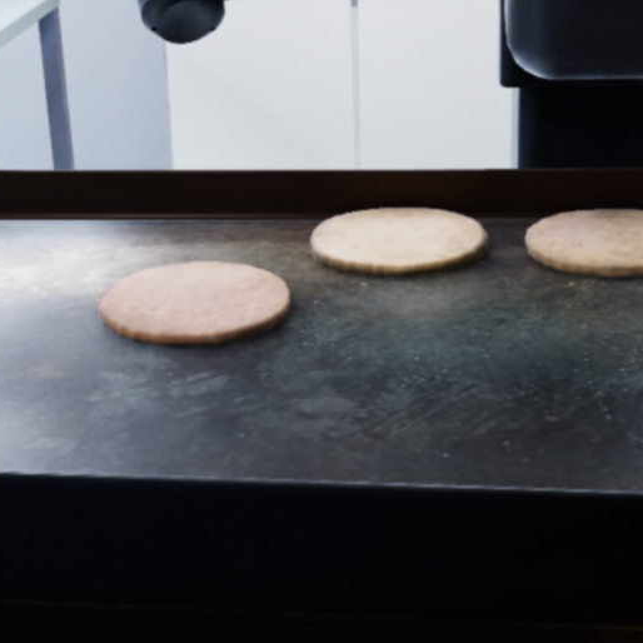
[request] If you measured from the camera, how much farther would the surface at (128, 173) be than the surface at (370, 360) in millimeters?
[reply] 224 mm.
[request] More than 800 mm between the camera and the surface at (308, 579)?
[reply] No.
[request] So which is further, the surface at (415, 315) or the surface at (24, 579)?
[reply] The surface at (415, 315).
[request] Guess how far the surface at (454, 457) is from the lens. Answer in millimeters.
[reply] 690 mm.
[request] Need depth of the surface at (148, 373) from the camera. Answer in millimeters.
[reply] 786 mm.
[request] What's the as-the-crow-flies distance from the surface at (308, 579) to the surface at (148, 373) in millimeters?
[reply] 252 mm.
